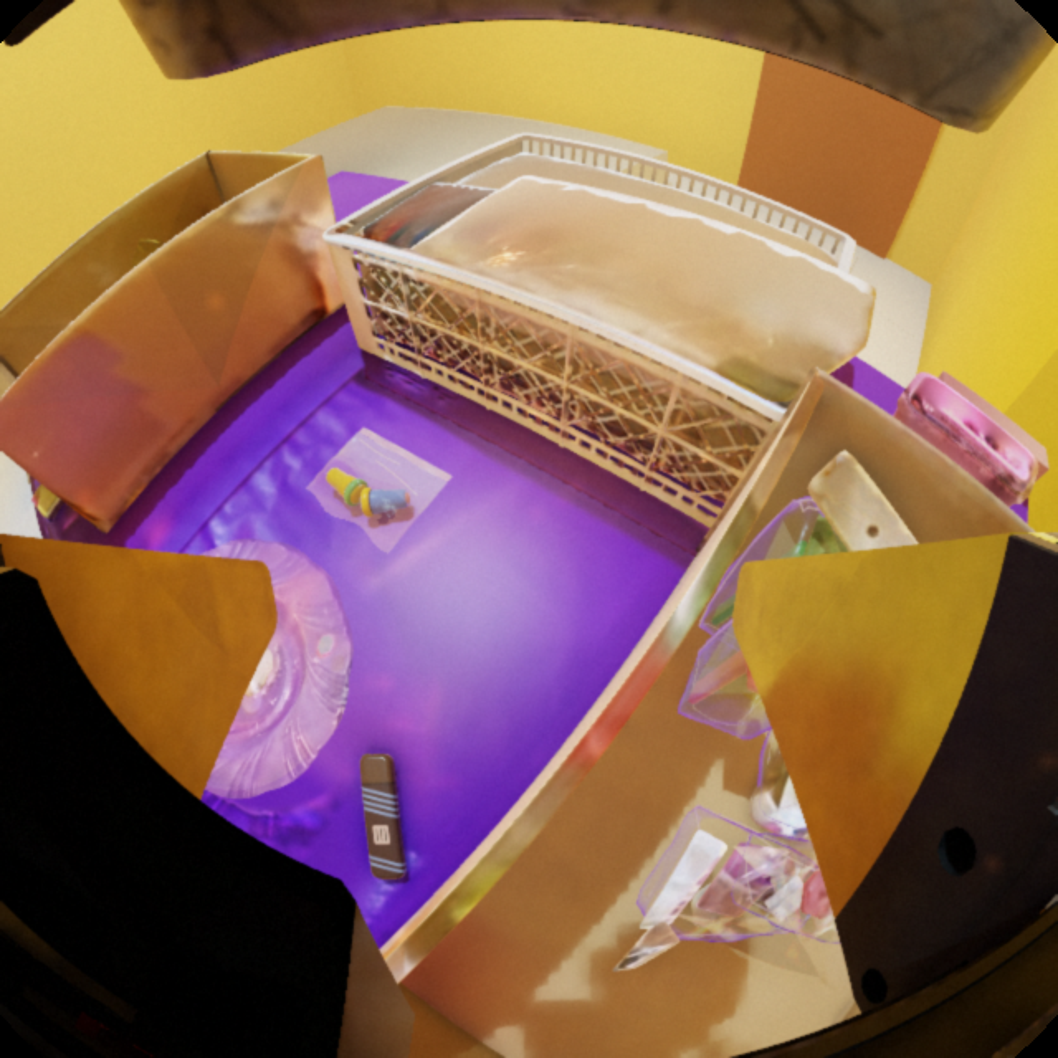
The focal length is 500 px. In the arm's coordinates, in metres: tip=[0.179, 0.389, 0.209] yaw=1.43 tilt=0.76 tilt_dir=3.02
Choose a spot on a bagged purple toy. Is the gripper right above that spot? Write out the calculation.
Bagged purple toy: pixel (680, 895)
Spot straight below the gripper: (528, 721)
Gap right in the picture ≈ 0.077 m
Gap up in the picture ≈ -0.104 m
Picture right, in the arm's axes = (cos(yaw), sin(yaw)) = (cos(1.43), sin(1.43)) = (0.140, 0.990)
Picture up, in the arm's axes = (-sin(yaw), cos(yaw)) = (-0.990, 0.140)
Move = gap right × picture right + gap up × picture up = 0.077 × (0.140, 0.990) + (-0.104) × (-0.990, 0.140) = (0.114, 0.062) m
New position = tip + move = (0.179, 0.389) + (0.114, 0.062) = (0.293, 0.451) m
Length of the move = √(0.114² + 0.062²) = 0.130 m
Lined up (within 0.02 m)? 0.130 ≥ 0.02, so no
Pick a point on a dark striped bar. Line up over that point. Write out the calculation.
Dark striped bar: pixel (392, 867)
Spot straight below the gripper: (528, 721)
Gap right in the picture ≈ -0.081 m
Gap up in the picture ≈ -0.097 m
Picture right, in the arm's axes = (cos(yaw), sin(yaw)) = (cos(1.43), sin(1.43)) = (0.140, 0.990)
Picture up, in the arm's axes = (-sin(yaw), cos(yaw)) = (-0.990, 0.140)
Move = gap right × picture right + gap up × picture up = -0.081 × (0.140, 0.990) + (-0.097) × (-0.990, 0.140) = (0.085, -0.094) m
New position = tip + move = (0.179, 0.389) + (0.085, -0.094) = (0.264, 0.295) m
Length of the move = √(0.085² + (-0.094)²) = 0.127 m
Lined up before the move (within 0.02 m)? 0.127 ≥ 0.02, so no
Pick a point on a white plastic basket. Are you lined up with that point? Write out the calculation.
White plastic basket: pixel (524, 265)
Spot straight below the gripper: (528, 721)
Gap right in the picture ≈ 0.002 m
Gap up in the picture ≈ 0.260 m
Picture right, in the arm's axes = (cos(yaw), sin(yaw)) = (cos(1.43), sin(1.43)) = (0.140, 0.990)
Picture up, in the arm's axes = (-sin(yaw), cos(yaw)) = (-0.990, 0.140)
Move = gap right × picture right + gap up × picture up = 0.002 × (0.140, 0.990) + 0.260 × (-0.990, 0.140) = (-0.257, 0.038) m
New position = tip + move = (0.179, 0.389) + (-0.257, 0.038) = (-0.078, 0.427) m
Length of the move = √((-0.257)² + 0.038²) = 0.260 m
Lined up (within 0.02 m)? 0.260 ≥ 0.02, so no
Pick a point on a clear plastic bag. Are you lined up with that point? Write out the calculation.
Clear plastic bag: pixel (382, 485)
Spot straight below the gripper: (528, 721)
Gap right in the picture ≈ -0.107 m
Gap up in the picture ≈ 0.165 m
Picture right, in the arm's axes = (cos(yaw), sin(yaw)) = (cos(1.43), sin(1.43)) = (0.140, 0.990)
Picture up, in the arm's axes = (-sin(yaw), cos(yaw)) = (-0.990, 0.140)
Move = gap right × picture right + gap up × picture up = -0.107 × (0.140, 0.990) + 0.165 × (-0.990, 0.140) = (-0.178, -0.083) m
New position = tip + move = (0.179, 0.389) + (-0.178, -0.083) = (0.001, 0.306) m
Length of the move = √((-0.178)² + (-0.083)²) = 0.196 m
Lined up (within 0.02 m)? 0.196 ≥ 0.02, so no
